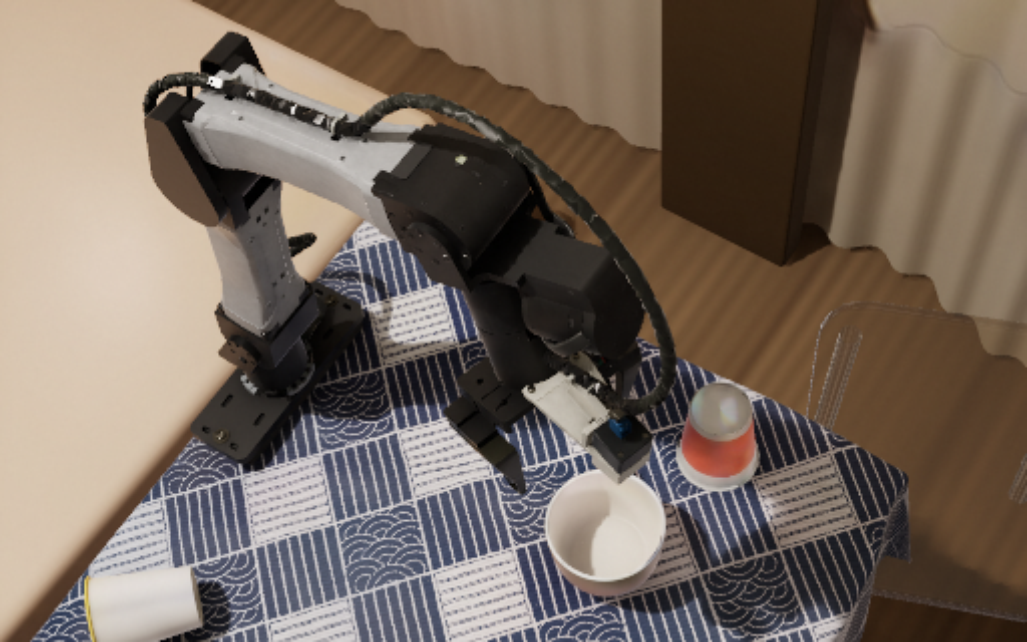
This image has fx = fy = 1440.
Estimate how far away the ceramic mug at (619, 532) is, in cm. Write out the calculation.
True size ≈ 10.4 cm
Edges: (545, 532), (665, 532)
Size in pixels = 665 - 545 = 120 px
Depth = focal length × true size / size in pixels = 1440 × 10.4 / 120 = 124.8 cm
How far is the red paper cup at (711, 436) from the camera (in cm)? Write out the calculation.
True size ≈ 6.7 cm
Edges: (680, 436), (753, 436)
Size in pixels = 753 - 680 = 73 px
Depth = focal length × true size / size in pixels = 1440 × 6.7 / 73 = 132.2 cm
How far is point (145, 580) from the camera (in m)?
1.266
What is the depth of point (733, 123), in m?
2.119
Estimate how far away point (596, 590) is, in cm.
124.8
